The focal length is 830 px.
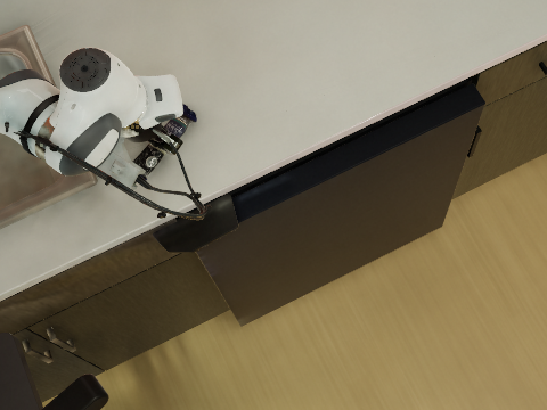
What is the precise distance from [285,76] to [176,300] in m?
0.62

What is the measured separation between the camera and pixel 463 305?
2.20 m

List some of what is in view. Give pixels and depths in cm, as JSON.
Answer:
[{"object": "appliance door", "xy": [360, 178], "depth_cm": 156.7}]

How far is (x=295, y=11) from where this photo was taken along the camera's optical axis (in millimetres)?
1553

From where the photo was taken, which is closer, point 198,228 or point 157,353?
point 198,228

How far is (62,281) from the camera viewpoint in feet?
4.85

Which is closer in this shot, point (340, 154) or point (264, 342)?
point (340, 154)

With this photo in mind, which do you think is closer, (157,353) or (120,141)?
(120,141)

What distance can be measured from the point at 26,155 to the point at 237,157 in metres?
0.44

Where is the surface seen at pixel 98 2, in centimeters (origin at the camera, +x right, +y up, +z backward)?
(-33.3, 38.6, -159.5)

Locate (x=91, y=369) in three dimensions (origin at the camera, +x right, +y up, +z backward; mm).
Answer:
(-445, -404, -2051)

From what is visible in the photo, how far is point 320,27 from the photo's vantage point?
1537mm

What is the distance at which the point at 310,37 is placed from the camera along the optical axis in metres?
1.53

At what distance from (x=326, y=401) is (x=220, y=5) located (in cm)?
108.6

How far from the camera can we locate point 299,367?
86.00 inches

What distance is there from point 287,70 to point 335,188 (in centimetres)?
23.7

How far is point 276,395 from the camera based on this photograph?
2.17 metres

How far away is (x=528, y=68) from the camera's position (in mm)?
1600
